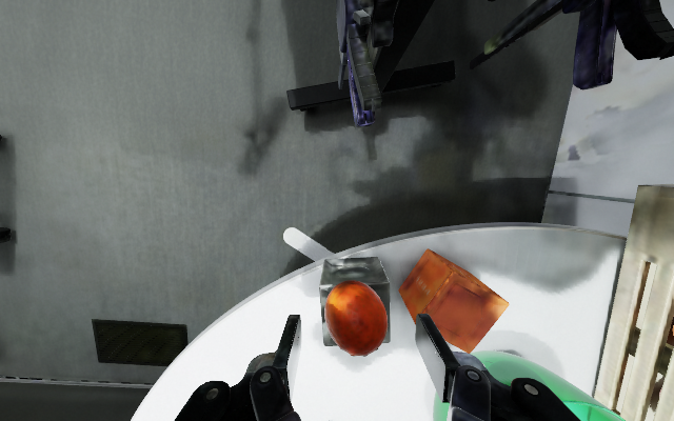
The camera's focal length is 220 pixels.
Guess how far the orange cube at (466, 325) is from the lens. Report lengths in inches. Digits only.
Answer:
7.1
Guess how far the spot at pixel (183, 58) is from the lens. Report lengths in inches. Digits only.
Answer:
33.7
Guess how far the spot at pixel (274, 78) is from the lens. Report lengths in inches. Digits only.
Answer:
34.2
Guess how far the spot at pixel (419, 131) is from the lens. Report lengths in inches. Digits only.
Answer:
35.4
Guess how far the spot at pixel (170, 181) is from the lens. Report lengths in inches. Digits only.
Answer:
37.2
